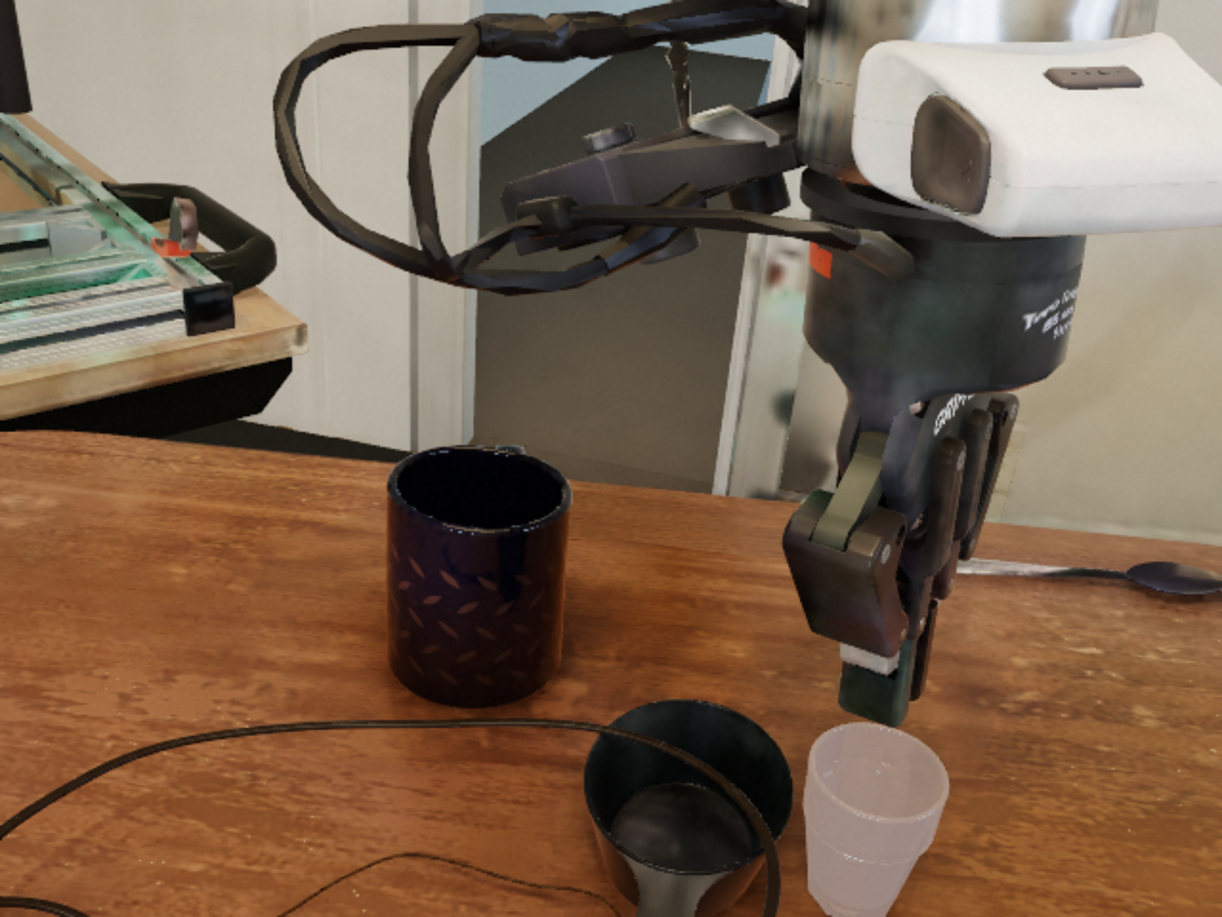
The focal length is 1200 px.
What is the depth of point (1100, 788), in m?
0.530
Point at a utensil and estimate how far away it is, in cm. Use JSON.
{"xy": [1165, 581], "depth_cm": 67.4}
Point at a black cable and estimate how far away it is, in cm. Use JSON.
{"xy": [776, 898], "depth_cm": 41.0}
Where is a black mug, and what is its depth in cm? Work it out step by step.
Pixel: (447, 648)
Opposite edges: (479, 445), (479, 708)
Size in the image = 708 − 445 = 263 px
Physical size ≈ 12.2 cm
Depth = focal length × physical size ÷ size in the image = 1200 × 12.2 ÷ 263 = 55.7 cm
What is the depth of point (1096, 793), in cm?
52.7
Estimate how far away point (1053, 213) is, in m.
0.246
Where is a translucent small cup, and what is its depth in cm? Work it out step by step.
Pixel: (900, 805)
Opposite edges: (805, 819), (938, 819)
Size in the image = 938 − 805 = 133 px
Physical size ≈ 4.8 cm
Depth = focal length × physical size ÷ size in the image = 1200 × 4.8 ÷ 133 = 43.3 cm
